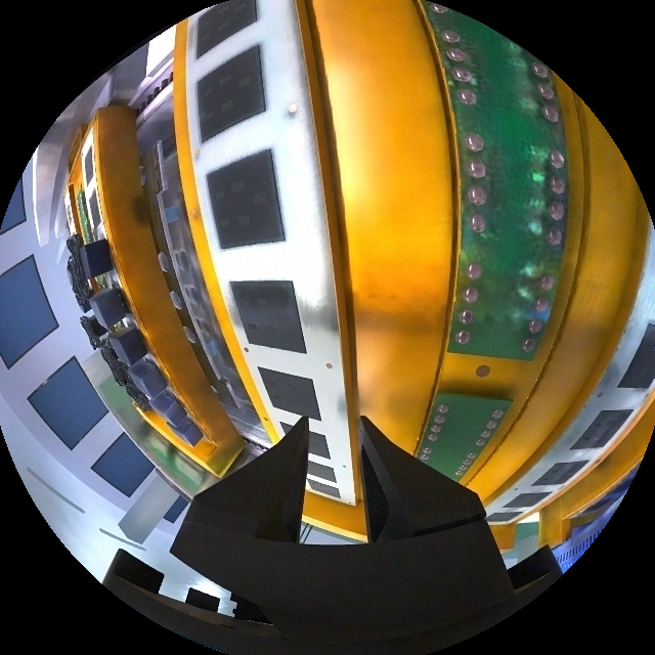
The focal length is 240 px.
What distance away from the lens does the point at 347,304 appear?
10.8 centimetres

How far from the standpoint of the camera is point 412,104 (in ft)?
0.17

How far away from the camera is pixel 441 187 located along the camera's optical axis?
0.219ft

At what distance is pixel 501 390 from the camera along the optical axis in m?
0.10

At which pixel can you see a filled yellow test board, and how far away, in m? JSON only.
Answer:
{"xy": [129, 301], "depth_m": 0.195}

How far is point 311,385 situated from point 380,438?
0.06 metres

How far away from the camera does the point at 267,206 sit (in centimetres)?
8.4

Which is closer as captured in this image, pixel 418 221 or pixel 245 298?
pixel 418 221

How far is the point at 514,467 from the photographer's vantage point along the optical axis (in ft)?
0.39

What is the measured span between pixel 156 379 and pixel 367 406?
0.860ft

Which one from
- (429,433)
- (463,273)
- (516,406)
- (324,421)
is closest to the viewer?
(463,273)

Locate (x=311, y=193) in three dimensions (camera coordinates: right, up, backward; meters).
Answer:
(-0.006, 0.048, -0.076)

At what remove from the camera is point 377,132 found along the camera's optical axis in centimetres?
6.4

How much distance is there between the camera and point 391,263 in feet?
0.29

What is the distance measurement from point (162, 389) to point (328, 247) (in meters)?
0.29

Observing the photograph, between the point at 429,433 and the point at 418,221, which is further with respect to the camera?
the point at 429,433

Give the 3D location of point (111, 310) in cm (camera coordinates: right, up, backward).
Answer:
(-23.5, 1.8, -17.9)

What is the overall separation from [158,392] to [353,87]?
34.2 centimetres
